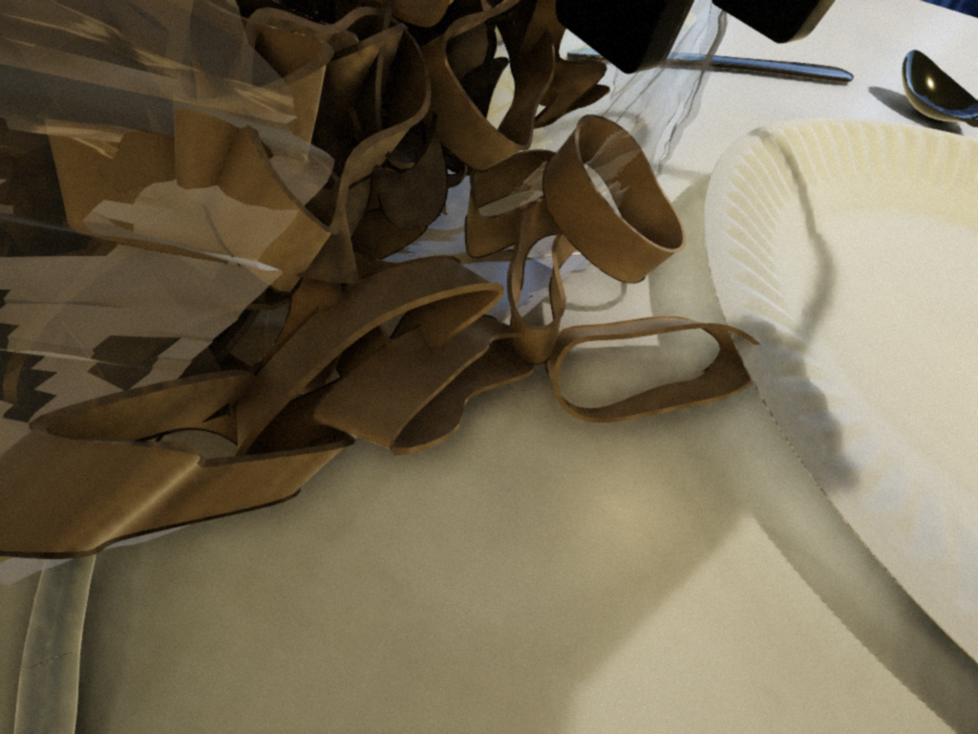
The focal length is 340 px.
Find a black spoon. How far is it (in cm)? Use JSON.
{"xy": [916, 72], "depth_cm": 20.6}
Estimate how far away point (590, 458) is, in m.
0.079
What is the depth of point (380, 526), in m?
0.068
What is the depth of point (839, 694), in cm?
6.1
